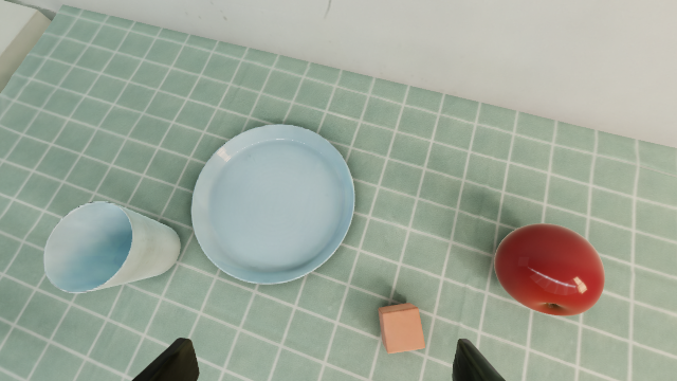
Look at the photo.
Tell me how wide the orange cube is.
39 millimeters.
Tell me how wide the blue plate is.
182 millimeters.
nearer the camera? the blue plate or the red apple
The red apple.
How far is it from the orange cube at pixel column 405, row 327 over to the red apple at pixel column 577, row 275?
143 millimeters.
